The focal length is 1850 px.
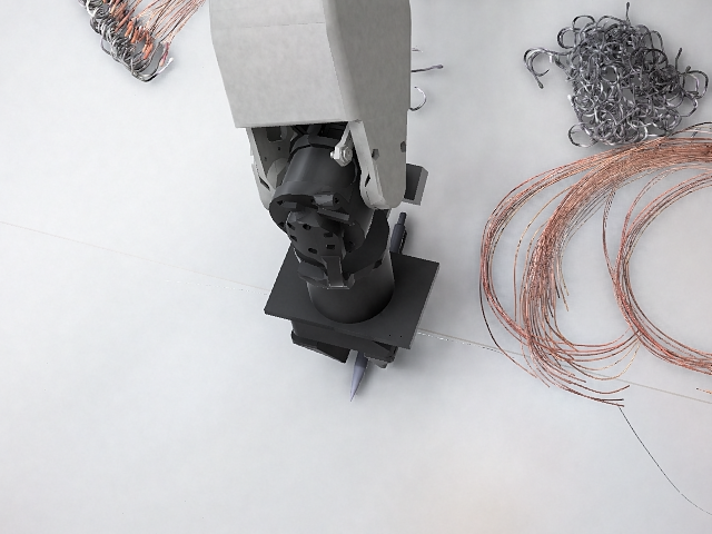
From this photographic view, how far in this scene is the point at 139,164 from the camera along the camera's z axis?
4.570 ft

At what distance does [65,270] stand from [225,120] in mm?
164

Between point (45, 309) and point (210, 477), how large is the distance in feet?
0.599

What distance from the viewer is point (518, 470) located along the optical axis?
50.59 inches

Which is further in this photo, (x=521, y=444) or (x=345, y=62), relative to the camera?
(x=521, y=444)

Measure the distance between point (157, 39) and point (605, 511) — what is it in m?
0.491

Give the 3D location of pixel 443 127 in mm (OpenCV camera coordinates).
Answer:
(64, -102, 1353)

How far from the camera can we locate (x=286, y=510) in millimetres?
1310

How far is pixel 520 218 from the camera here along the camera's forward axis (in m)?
1.326

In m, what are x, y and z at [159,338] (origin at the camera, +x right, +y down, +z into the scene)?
(-0.144, 0.053, 1.358)

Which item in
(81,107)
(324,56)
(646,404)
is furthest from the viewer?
(81,107)

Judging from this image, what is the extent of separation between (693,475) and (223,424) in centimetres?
33.4

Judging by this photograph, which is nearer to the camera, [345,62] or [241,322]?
[345,62]

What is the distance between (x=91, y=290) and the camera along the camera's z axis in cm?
137.7

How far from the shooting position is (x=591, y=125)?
1.332 metres

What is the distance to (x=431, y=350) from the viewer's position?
1.317 meters

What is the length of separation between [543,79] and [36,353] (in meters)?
0.424

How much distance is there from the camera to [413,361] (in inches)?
51.87

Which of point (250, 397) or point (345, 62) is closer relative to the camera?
point (345, 62)

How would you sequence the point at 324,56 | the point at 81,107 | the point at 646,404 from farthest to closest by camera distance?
the point at 81,107
the point at 646,404
the point at 324,56

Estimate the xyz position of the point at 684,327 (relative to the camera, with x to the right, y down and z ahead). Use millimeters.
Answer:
(228, 42, 1285)

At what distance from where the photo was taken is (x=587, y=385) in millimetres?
1289

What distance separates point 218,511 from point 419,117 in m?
0.320
